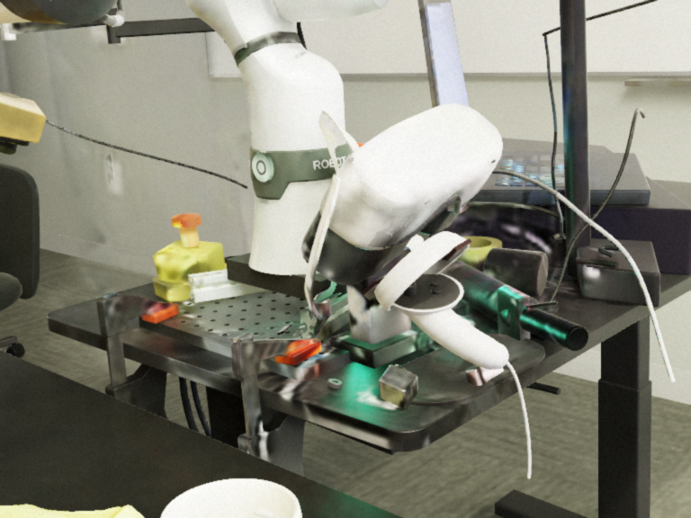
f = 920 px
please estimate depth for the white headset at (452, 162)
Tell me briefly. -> Maybe 847 millimeters.
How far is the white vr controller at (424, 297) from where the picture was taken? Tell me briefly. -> Close to 842 millimeters.
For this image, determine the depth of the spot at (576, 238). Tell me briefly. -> Roughly 1041 millimeters from the viewpoint.
